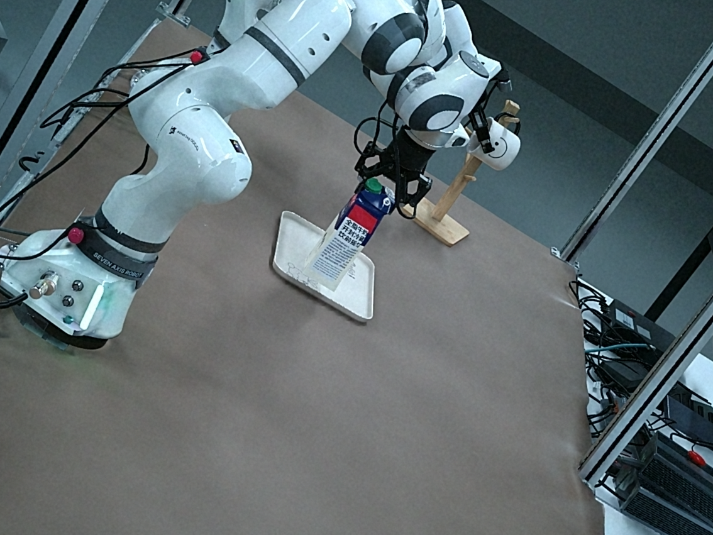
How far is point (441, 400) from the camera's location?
3.261 m

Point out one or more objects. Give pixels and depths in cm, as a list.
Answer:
- white cup (506, 141): 389.9 cm
- wooden cup rack (433, 223): 403.8 cm

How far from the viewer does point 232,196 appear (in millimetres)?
2525

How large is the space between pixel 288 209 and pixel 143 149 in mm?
352

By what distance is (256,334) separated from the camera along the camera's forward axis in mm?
3043

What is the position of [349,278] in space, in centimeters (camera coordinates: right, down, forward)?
(-1.3, 2.1, 349.4)

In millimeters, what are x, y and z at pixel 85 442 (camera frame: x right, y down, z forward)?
(-380, 246, 2439)

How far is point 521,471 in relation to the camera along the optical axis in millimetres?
3200

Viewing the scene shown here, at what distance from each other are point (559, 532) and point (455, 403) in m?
0.341

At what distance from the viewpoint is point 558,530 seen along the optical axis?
308.1 centimetres

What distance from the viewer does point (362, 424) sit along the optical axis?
9.797 feet

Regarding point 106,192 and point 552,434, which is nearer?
point 106,192

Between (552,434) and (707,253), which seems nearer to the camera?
(552,434)

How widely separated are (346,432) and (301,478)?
0.778ft

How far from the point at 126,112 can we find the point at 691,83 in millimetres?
1438

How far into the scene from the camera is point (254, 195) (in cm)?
358.2

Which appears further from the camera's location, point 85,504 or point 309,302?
point 309,302

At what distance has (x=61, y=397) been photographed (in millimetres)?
2504
